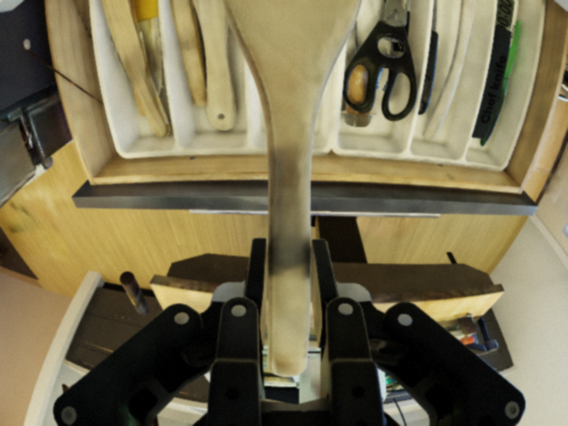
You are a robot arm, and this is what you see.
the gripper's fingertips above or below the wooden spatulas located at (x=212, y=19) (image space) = below
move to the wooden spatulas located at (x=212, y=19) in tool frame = 0.08 meters left; 0.15 meters up; 0.19 meters forward
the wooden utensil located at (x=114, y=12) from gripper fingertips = 0.32 meters
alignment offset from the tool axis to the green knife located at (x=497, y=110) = 0.31 meters right; 0.07 meters up
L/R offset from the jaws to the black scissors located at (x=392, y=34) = 0.11 meters right
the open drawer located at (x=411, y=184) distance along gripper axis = 0.16 meters
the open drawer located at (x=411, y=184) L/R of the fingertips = right
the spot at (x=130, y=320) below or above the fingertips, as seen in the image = below
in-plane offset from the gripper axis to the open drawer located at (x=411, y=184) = 0.14 meters right; 0.03 meters down
